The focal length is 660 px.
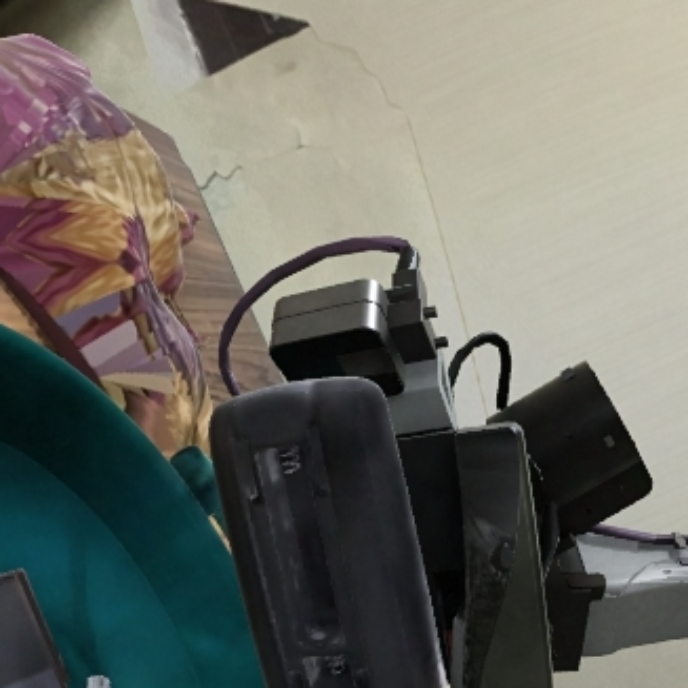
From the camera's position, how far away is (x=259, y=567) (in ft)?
0.500

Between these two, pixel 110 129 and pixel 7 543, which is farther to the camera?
pixel 110 129

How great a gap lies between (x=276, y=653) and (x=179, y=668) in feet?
0.661

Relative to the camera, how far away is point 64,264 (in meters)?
0.379

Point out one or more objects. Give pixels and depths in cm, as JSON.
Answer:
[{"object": "patterned cloth", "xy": [99, 192], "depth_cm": 42.1}]

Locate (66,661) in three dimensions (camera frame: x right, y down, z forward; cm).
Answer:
(-12.6, 13.7, 25.2)

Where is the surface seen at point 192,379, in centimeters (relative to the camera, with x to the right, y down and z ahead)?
(-10.6, 2.4, 45.4)

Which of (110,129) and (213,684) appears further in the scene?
(110,129)

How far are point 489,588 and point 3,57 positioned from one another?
18.15 inches

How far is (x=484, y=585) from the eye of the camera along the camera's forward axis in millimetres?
191

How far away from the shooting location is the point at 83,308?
0.381 metres

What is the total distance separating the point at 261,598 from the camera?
15.2 centimetres

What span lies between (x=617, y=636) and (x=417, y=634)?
0.223 metres

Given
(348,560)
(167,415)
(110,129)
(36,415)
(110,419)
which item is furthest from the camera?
(110,129)

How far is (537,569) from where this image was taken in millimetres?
206

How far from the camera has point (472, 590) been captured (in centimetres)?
19.1

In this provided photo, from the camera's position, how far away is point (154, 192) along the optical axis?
48.7 centimetres

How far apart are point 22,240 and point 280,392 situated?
283mm
